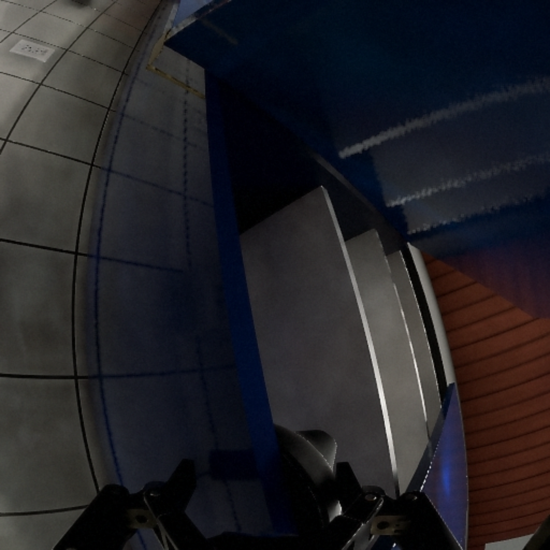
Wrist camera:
point <321, 192> lateral side relative to the gripper: right
gripper nearer point <159, 218> vs point <514, 244>: point <159, 218>
gripper approach offset of point <321, 192> (cm): 23.0
up/down move to align with point <321, 192> (tool frame) (cm; positive means down): -28.7
